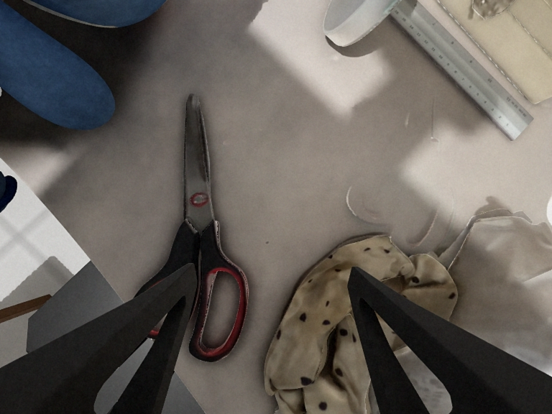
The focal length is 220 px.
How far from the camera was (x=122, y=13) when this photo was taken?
12.4cm

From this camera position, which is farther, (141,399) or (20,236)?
(20,236)

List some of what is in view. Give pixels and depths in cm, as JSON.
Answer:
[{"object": "blue plush toy", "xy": [49, 89], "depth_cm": 11.5}, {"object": "steel ruler", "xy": [507, 111], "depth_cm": 20.8}]

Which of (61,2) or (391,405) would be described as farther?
(61,2)

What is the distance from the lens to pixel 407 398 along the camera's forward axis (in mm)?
78

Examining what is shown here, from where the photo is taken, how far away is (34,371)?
4.4cm

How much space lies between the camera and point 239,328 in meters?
0.17

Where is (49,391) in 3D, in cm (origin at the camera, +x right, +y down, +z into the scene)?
(-4.1, 3.4, 4.0)

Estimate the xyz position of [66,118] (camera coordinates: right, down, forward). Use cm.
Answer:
(-12.2, -5.1, 12.8)

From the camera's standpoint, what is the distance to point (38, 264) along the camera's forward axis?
0.85 metres

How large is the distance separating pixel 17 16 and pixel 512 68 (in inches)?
14.35

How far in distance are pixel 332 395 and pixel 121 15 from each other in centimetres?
27.5

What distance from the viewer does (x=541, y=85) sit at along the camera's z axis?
0.20m

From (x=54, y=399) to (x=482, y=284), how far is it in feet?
0.77

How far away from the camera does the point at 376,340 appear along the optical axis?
9.0 cm

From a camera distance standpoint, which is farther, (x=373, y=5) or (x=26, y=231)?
(x=26, y=231)

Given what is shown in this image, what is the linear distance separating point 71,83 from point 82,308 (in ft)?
2.50

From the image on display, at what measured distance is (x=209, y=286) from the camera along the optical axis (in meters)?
0.17
